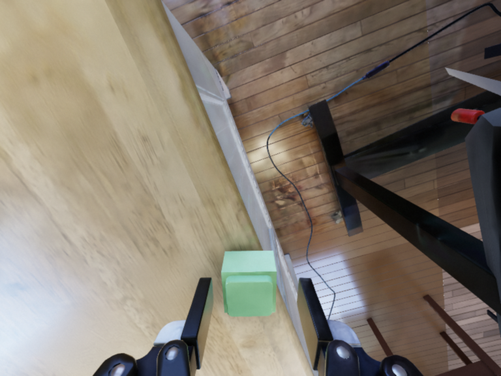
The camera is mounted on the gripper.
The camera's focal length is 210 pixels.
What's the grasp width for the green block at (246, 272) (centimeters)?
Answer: 3.2 cm
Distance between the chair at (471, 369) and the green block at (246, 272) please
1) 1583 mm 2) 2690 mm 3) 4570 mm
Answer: 1)
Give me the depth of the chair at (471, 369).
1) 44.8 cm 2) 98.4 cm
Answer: 2)
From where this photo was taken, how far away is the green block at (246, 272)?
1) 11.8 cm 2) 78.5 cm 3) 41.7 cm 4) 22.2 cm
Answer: 1)
